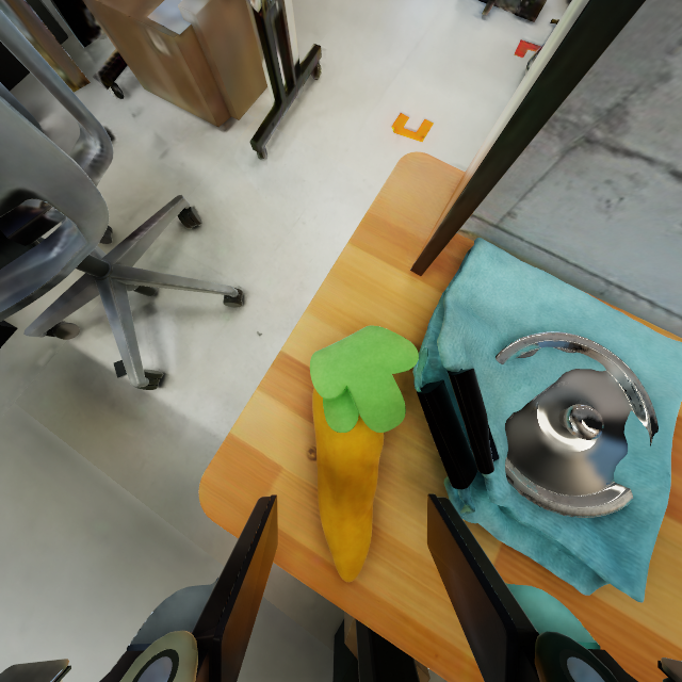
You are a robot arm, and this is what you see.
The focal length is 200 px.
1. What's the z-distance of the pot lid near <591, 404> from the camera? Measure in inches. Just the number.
4.5
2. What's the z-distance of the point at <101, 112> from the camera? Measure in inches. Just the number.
34.3
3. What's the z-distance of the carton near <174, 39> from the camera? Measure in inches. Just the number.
24.9
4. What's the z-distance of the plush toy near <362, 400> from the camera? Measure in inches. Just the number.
3.7
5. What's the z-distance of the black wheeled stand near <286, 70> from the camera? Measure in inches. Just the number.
29.7
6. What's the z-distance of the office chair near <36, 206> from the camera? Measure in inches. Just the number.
13.0
